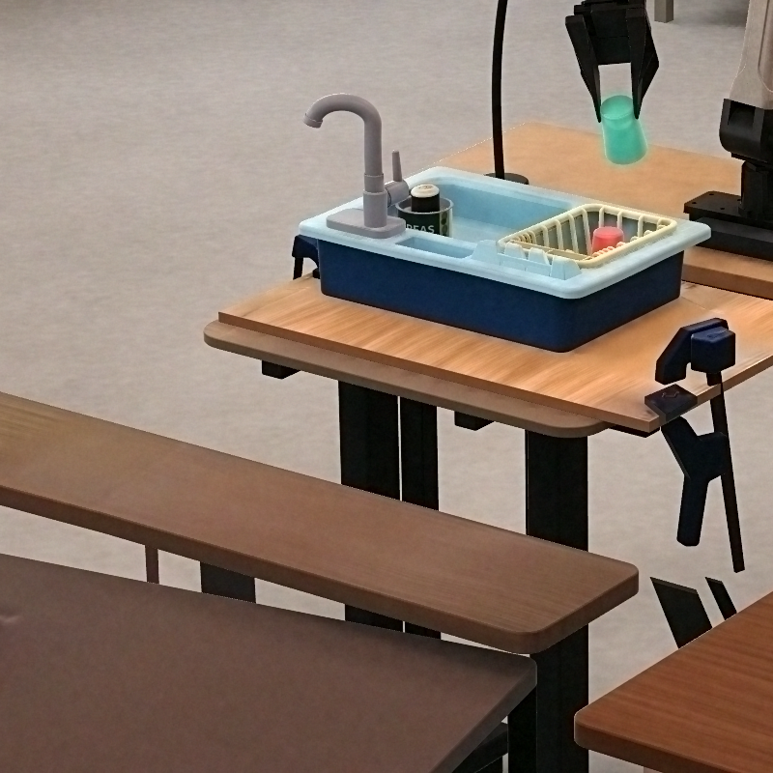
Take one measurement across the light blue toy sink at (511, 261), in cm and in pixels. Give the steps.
Physical span ≈ 42.7 cm
Edge pixels: (312, 217), (677, 298)
Span in pixels = √((677 - 312)² + (298 - 217)²) = 374 px
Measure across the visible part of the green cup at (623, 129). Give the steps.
Physical span ≈ 7.9 cm
Edge pixels: (619, 94), (627, 164)
Span in pixels = √((627 - 619)² + (164 - 94)²) = 70 px
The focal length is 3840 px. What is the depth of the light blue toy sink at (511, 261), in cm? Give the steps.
Distance = focal length × physical span / span in pixels = 3840 × 42.7 / 374 = 438.4 cm
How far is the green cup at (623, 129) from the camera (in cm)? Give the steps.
Distance = focal length × physical span / span in pixels = 3840 × 7.9 / 70 = 433.4 cm
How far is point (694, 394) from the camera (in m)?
4.08
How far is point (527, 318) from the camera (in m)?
4.23
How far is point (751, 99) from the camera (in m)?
4.57
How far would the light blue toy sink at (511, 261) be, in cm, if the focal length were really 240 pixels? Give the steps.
Distance = focal length × physical span / span in pixels = 240 × 42.7 / 374 = 27.4 cm
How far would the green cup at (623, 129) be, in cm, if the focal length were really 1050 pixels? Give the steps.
Distance = focal length × physical span / span in pixels = 1050 × 7.9 / 70 = 118.5 cm
